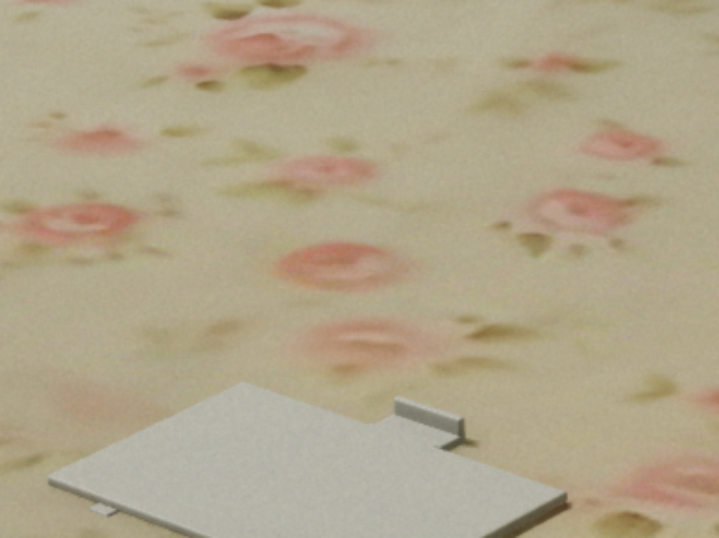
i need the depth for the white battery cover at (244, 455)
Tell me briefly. Roughly 584 millimeters from the viewpoint.
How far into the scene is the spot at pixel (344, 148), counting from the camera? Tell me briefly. Maybe 689 millimeters.
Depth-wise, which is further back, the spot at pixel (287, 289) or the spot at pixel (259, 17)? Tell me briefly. The spot at pixel (259, 17).
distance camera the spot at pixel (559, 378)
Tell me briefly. Around 607 millimeters.
